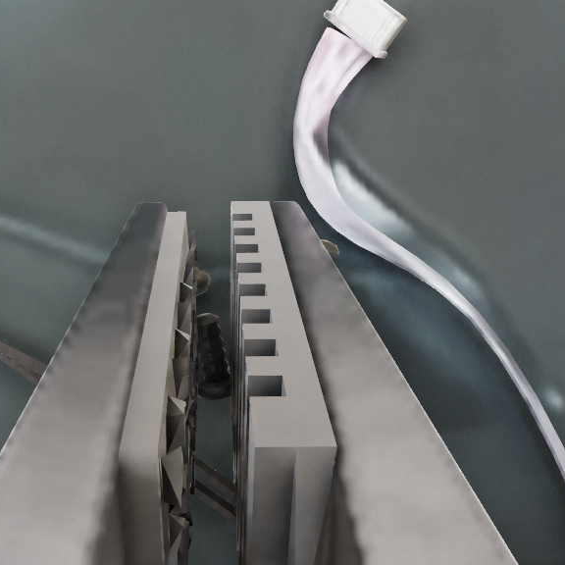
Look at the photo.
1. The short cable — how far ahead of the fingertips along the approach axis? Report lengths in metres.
0.056 meters
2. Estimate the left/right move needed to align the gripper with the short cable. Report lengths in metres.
0.021 meters right
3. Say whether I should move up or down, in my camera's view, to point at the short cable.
Up
